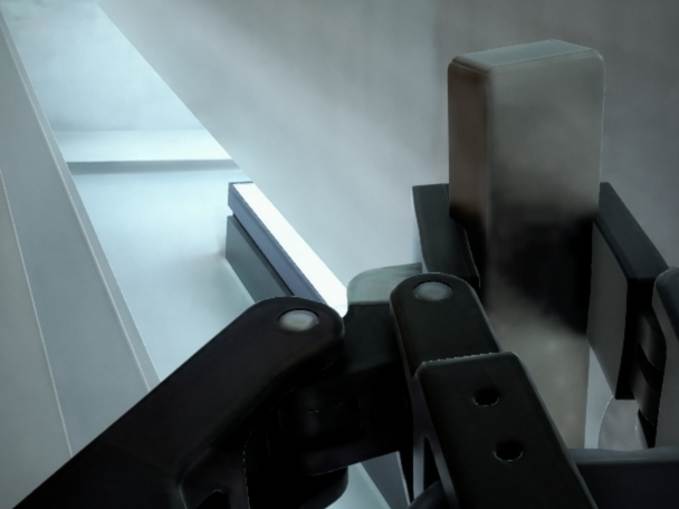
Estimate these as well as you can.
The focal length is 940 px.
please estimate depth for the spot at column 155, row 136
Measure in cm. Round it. 108
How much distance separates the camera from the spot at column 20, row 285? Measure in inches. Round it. 15
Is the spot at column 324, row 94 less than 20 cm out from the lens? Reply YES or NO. NO.
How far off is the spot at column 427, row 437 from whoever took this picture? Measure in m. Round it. 0.10
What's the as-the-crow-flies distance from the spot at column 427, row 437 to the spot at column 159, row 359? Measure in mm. 594
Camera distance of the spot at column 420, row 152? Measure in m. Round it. 0.31
